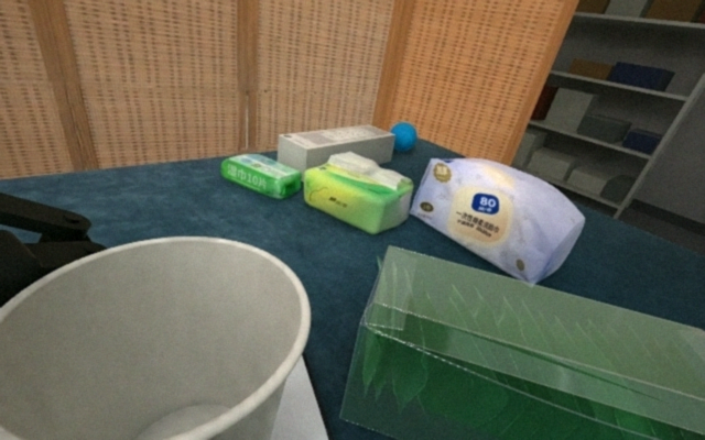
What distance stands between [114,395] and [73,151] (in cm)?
115.6

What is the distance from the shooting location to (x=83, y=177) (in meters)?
0.477

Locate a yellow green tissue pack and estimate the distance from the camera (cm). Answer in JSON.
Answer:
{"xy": [328, 186], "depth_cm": 47.4}

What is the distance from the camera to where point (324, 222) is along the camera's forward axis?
1.562ft

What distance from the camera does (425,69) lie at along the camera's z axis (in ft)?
3.808

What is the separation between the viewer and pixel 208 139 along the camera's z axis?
1.181 meters

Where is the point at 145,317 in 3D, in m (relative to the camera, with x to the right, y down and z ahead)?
(-0.074, 0.035, 0.120)

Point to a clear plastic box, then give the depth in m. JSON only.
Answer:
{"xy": [433, 406], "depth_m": 0.207}

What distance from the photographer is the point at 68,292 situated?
0.318 feet

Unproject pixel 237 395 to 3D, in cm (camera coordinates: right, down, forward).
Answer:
(-4.9, 7.4, 14.2)

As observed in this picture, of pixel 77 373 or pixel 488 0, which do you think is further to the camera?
pixel 488 0

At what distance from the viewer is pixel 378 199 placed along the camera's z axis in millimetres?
444

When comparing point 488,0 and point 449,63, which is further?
point 449,63

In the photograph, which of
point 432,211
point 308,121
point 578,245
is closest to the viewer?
point 432,211

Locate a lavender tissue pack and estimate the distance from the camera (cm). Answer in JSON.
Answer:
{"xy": [514, 201], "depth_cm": 41.8}

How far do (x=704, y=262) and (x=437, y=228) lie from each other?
46.8cm

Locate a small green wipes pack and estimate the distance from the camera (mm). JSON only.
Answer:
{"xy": [269, 178], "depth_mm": 504}

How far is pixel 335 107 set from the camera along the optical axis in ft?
4.101

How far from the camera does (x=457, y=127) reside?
3.889 feet

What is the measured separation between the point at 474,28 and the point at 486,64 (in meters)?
0.115

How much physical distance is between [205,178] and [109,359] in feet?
1.514
